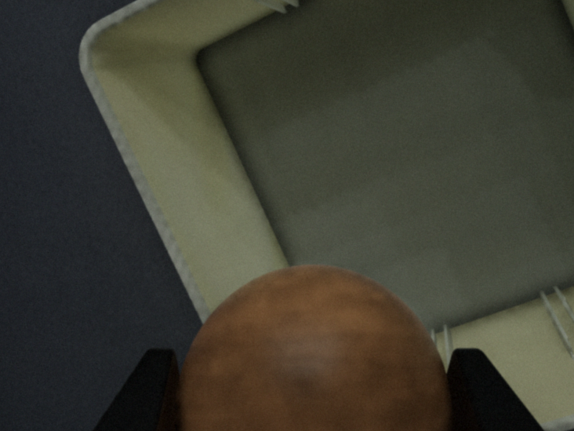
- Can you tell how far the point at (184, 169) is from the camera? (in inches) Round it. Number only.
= 7
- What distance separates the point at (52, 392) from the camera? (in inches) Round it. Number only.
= 10
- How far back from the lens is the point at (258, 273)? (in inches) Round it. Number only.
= 7
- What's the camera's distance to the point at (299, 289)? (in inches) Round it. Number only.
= 4
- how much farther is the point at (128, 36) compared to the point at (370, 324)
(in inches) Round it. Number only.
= 3
